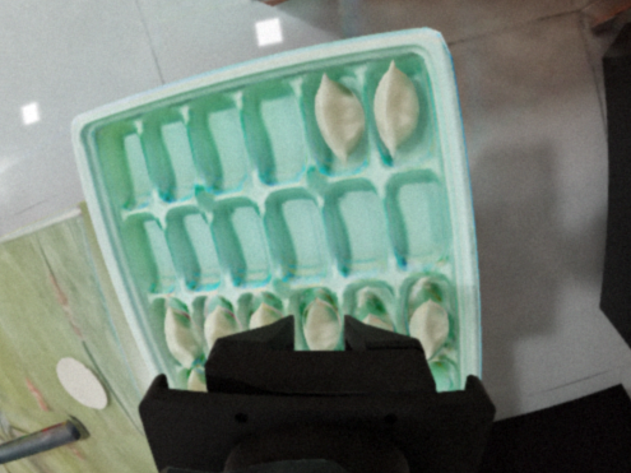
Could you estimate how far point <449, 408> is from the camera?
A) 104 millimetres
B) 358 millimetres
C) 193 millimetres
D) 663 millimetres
A) 104 millimetres
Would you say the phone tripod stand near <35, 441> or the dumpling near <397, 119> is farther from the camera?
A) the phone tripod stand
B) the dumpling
A) the phone tripod stand
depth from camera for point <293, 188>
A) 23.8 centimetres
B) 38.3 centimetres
A) 23.8 centimetres
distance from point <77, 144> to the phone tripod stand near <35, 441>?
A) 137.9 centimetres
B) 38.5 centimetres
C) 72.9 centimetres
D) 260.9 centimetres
B) 38.5 centimetres
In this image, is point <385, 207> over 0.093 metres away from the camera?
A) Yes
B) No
A) Yes
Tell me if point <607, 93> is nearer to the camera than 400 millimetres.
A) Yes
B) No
B) No
